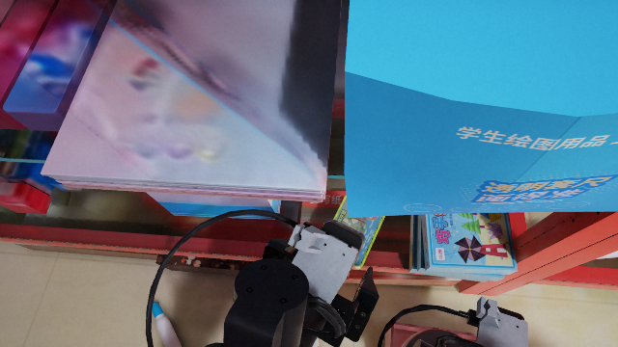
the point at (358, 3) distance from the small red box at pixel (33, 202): 63.0 centimeters.
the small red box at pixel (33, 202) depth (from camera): 58.0 centimeters.
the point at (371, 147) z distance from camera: 17.8 centimeters.
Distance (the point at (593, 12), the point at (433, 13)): 5.8 centimeters.
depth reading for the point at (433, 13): 14.7 centimeters.
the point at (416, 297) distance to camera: 66.0 centimeters.
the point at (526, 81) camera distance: 12.9 centimeters.
